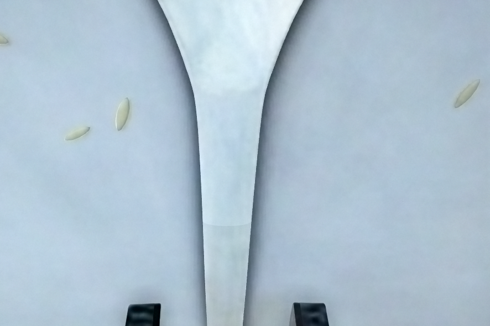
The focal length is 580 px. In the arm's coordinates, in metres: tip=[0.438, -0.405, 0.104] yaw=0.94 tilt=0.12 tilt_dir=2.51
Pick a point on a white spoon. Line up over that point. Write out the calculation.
White spoon: at (239, 11)
Going straight down, the gripper lands at: (223, 279)
Error right in the image ≈ 0.003 m
Error up in the image ≈ 0.064 m
Image right, in the arm's axes = (cos(yaw), sin(yaw)) = (cos(0.94), sin(0.94)) = (0.590, 0.808)
Image up, in the arm's axes = (-sin(yaw), cos(yaw)) = (-0.808, 0.590)
Move = error right * image right + error up * image up = 0.003 * (0.590, 0.808) + 0.064 * (-0.808, 0.590) = (-0.050, 0.040) m
Target = tip + move = (0.438, -0.405) + (-0.050, 0.040) = (0.388, -0.365) m
Distance to move = sqrt((-0.050)^2 + 0.040^2) = 0.064 m
Lined up before the move (within 0.02 m)? 0.064 >= 0.02, so no
